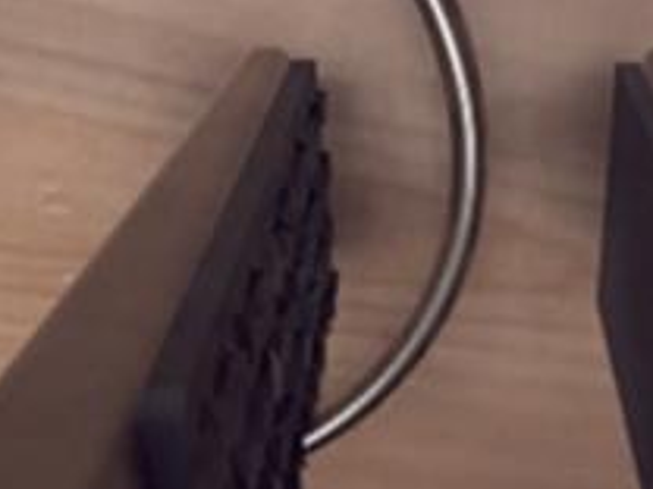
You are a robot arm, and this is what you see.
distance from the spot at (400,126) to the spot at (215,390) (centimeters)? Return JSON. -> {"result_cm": 5.4}
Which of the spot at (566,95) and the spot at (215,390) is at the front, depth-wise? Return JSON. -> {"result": "spot at (215,390)"}
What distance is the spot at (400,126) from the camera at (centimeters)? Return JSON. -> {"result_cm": 9.9}
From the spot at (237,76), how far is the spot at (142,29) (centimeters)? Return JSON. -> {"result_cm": 2.1}
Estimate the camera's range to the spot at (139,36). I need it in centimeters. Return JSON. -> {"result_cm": 9.8}
